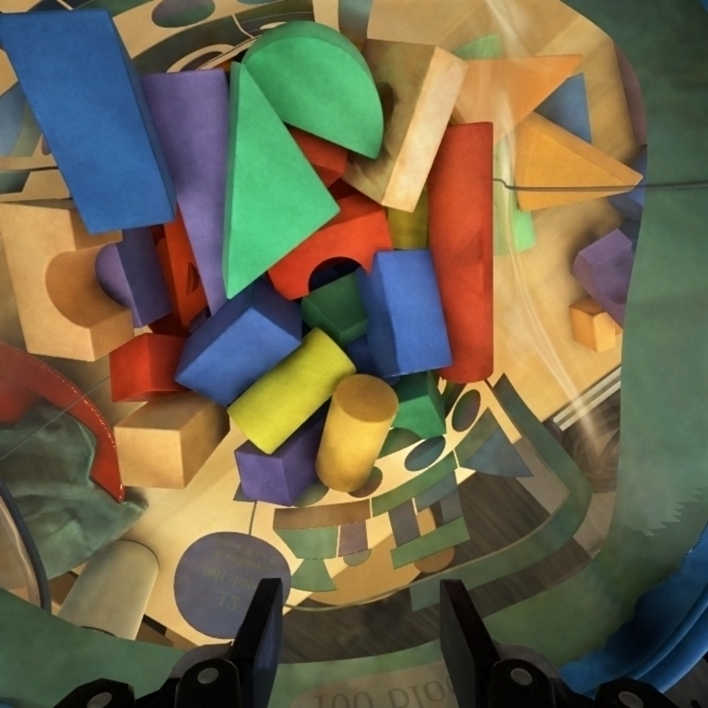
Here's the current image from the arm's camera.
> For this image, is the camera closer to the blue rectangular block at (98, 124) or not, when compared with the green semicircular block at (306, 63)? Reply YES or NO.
YES
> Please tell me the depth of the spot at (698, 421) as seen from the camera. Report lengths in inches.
4.7
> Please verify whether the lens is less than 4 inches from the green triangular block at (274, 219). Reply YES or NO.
NO
